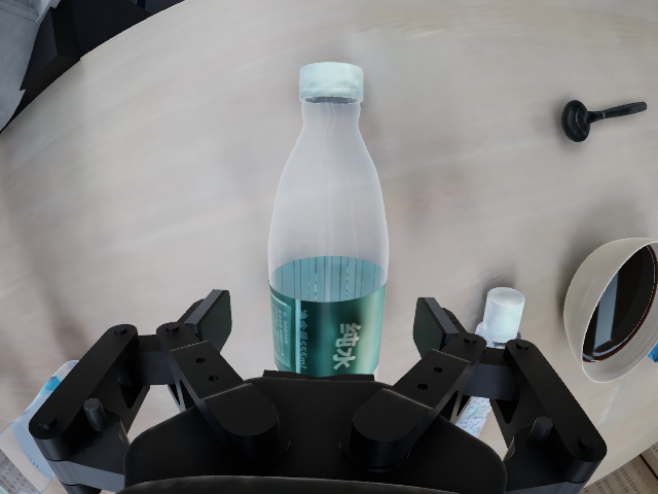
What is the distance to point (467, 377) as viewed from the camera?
0.281ft

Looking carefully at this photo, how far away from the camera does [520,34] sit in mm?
165

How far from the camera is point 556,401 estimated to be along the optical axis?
68 millimetres

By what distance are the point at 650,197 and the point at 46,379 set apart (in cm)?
63.3

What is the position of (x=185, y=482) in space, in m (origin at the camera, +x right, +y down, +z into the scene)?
(-0.015, 0.025, 0.028)

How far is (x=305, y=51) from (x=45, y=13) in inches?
7.74

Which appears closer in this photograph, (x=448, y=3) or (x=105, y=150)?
(x=448, y=3)

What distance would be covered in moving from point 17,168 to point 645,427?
0.841m

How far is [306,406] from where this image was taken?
7.4 cm

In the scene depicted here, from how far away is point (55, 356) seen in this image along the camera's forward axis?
248mm

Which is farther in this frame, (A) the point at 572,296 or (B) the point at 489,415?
(B) the point at 489,415

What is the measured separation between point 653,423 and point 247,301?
0.629m

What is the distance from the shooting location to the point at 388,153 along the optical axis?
0.634 ft

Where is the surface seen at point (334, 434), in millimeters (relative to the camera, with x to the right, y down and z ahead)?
(1, 41, 65)

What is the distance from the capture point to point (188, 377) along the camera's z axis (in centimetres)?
7.2

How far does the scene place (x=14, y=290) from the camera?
0.227 meters

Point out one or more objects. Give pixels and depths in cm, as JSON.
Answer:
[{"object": "black spoon", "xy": [581, 119], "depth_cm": 17.9}, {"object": "round container", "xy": [625, 288], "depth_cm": 18.4}, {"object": "clear bottle", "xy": [348, 263], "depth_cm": 14.7}]

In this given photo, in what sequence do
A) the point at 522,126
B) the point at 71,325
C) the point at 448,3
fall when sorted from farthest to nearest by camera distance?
the point at 71,325
the point at 522,126
the point at 448,3
